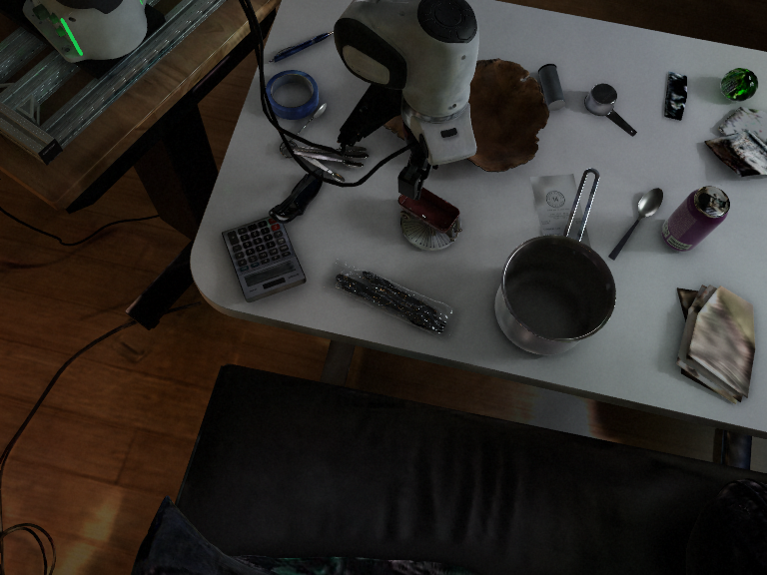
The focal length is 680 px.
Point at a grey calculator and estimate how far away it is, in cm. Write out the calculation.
Location: (259, 249)
Edge pixels: (233, 268), (292, 247)
Size in pixels = √((292 - 233)² + (268 - 247)²) = 63 px
Physical size ≈ 10.1 cm
Depth = focal length · physical size / size in pixels = 680 · 10.1 / 63 = 109.0 cm
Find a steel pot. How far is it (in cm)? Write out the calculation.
Location: (535, 313)
Edge pixels: (534, 237), (614, 309)
Size in pixels = √((614 - 534)² + (309 - 237)²) = 108 px
Physical size ≈ 15.9 cm
Depth = focal length · physical size / size in pixels = 680 · 15.9 / 108 = 100.1 cm
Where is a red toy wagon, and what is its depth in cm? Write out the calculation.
Location: (442, 210)
Edge pixels: (424, 223), (440, 197)
Size in pixels = √((440 - 424)² + (223 - 197)²) = 31 px
Physical size ≈ 5.2 cm
Depth = focal length · physical size / size in pixels = 680 · 5.2 / 31 = 114.1 cm
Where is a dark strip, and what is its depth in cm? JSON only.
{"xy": [672, 101], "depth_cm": 128.4}
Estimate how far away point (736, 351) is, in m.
1.089
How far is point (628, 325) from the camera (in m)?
1.112
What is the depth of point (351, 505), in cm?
119.1
